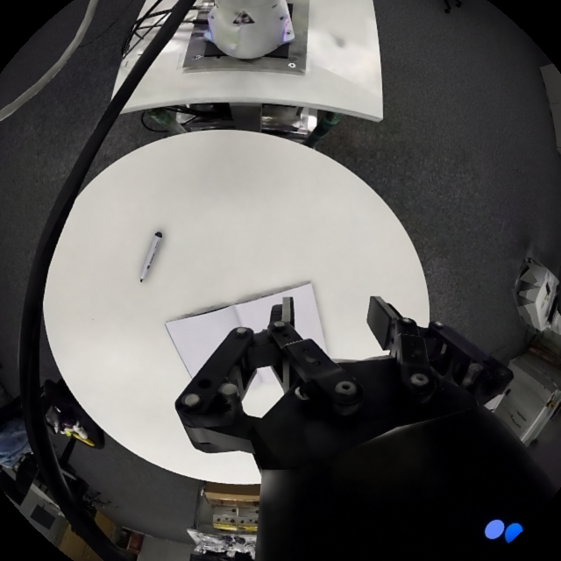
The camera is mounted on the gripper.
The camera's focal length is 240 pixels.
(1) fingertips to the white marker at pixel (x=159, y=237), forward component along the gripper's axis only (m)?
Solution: 0.293 m
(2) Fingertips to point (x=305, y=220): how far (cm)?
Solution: 34.5 cm
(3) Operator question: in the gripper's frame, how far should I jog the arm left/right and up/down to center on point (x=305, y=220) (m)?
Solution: right 0.007 m, then up 0.036 m
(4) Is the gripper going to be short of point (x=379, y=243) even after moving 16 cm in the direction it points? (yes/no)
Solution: yes
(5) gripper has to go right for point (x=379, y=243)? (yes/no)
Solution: yes
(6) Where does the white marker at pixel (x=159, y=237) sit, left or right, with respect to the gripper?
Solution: left
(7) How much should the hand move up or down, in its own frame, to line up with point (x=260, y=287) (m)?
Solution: down 0.104 m
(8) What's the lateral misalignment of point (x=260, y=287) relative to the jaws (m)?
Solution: left 0.086 m
